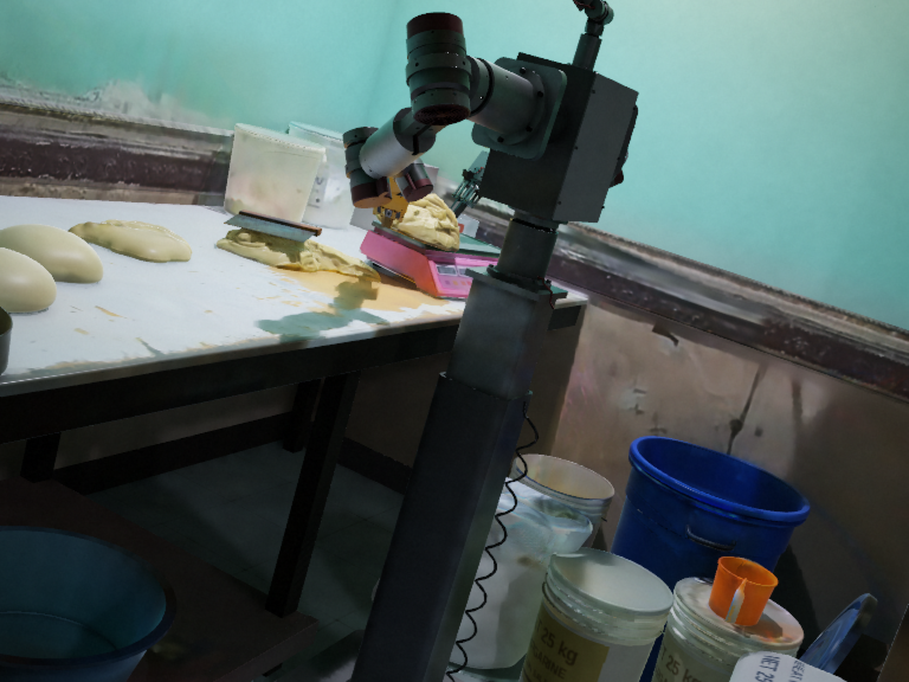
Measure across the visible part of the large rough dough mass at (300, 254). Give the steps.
Actual size ≈ 37.3 cm
Edges: (216, 242), (366, 264)
Size in pixels = √((366 - 216)² + (264 - 242)²) = 152 px
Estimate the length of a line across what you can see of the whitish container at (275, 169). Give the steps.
Actual size ≈ 22.7 cm
Edges: (229, 169), (310, 192)
Size in pixels = √((310 - 229)² + (192 - 169)²) = 84 px
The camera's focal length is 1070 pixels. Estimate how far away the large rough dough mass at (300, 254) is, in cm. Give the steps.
Depth = focal length × actual size / size in pixels = 1070 × 37.3 / 152 = 262.6 cm
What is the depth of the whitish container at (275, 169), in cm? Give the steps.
Depth = focal length × actual size / size in pixels = 1070 × 22.7 / 84 = 289.2 cm
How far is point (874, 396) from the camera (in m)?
2.978
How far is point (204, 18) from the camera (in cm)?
278.4
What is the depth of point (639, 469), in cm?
284.0
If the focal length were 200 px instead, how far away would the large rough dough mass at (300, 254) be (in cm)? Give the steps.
Depth = focal length × actual size / size in pixels = 200 × 37.3 / 152 = 49.1 cm
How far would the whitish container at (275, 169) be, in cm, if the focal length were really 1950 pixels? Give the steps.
Depth = focal length × actual size / size in pixels = 1950 × 22.7 / 84 = 527.0 cm
